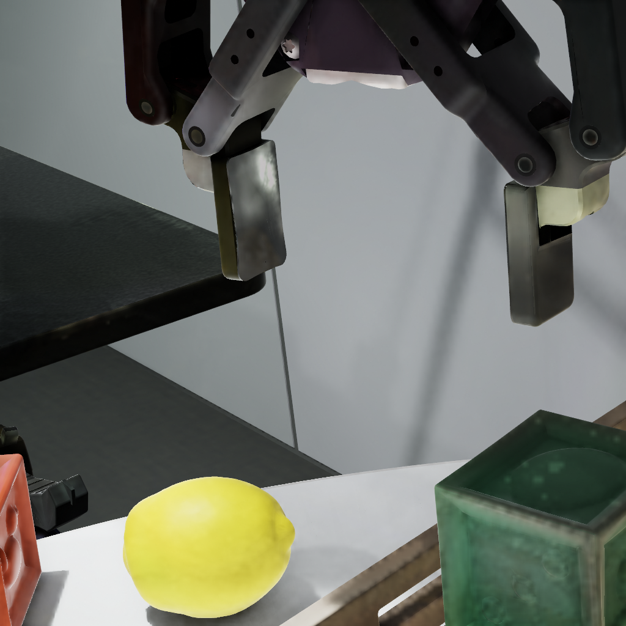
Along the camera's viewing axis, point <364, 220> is 200 centimeters out.
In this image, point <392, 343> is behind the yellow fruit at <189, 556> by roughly 146 centimeters.
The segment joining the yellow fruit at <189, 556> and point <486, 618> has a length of 15 centimeters.
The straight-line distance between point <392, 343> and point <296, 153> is 28 centimeters.
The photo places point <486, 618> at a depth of 46 centimeters.
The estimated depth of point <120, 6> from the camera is 236 centimeters.
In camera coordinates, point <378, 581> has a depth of 51 centimeters.
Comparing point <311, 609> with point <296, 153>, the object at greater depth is point <296, 153>.
